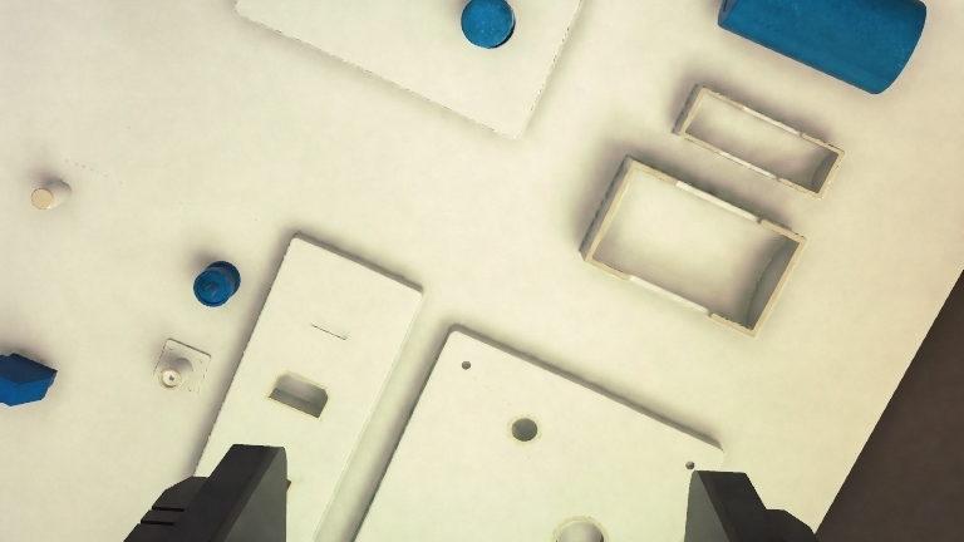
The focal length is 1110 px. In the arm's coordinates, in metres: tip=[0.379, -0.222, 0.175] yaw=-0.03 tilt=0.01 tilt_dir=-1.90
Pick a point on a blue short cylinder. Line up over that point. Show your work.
Blue short cylinder: pixel (498, 18)
Where the gripper would land: (504, 222)
Offset right in the image ≈ -0.005 m
Offset up in the image ≈ 0.071 m
Image right, in the arm's axes = (cos(yaw), sin(yaw)) = (cos(-0.03), sin(-0.03)) = (1.000, -0.030)
Image up, in the arm's axes = (-sin(yaw), cos(yaw)) = (0.030, 1.000)
Move = offset right * image right + offset up * image up = -0.005 * (1.000, -0.030) + 0.071 * (0.030, 1.000) = (-0.003, 0.071) m
Goal = tip + move = (0.379, -0.222) + (-0.003, 0.071) = (0.376, -0.151) m
Length of the move = sqrt((-0.003)^2 + 0.071^2) = 0.071 m
Lined up before moving (within 0.02 m)? 0.071 >= 0.02, so no
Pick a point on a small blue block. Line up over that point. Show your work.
Small blue block: pixel (32, 379)
Where the gripper would land: (504, 222)
Offset right in the image ≈ -0.167 m
Offset up in the image ≈ -0.063 m
Image right, in the arm's axes = (cos(yaw), sin(yaw)) = (cos(-0.03), sin(-0.03)) = (1.000, -0.030)
Image up, in the arm's axes = (-sin(yaw), cos(yaw)) = (0.030, 1.000)
Move = offset right * image right + offset up * image up = -0.167 * (1.000, -0.030) + (-0.063) * (0.030, 1.000) = (-0.169, -0.058) m
Goal = tip + move = (0.379, -0.222) + (-0.169, -0.058) = (0.210, -0.280) m
Length of the move = sqrt((-0.169)^2 + (-0.058)^2) = 0.179 m
Lined up before moving (within 0.02 m)? 0.179 >= 0.02, so no
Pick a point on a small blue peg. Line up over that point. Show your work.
Small blue peg: pixel (211, 286)
Where the gripper would land: (504, 222)
Offset right in the image ≈ -0.102 m
Offset up in the image ≈ -0.025 m
Image right, in the arm's axes = (cos(yaw), sin(yaw)) = (cos(-0.03), sin(-0.03)) = (1.000, -0.030)
Image up, in the arm's axes = (-sin(yaw), cos(yaw)) = (0.030, 1.000)
Move = offset right * image right + offset up * image up = -0.102 * (1.000, -0.030) + (-0.025) * (0.030, 1.000) = (-0.103, -0.022) m
Goal = tip + move = (0.379, -0.222) + (-0.103, -0.022) = (0.276, -0.244) m
Length of the move = sqrt((-0.103)^2 + (-0.022)^2) = 0.105 m
Lined up before moving (within 0.02 m)? 0.105 >= 0.02, so no
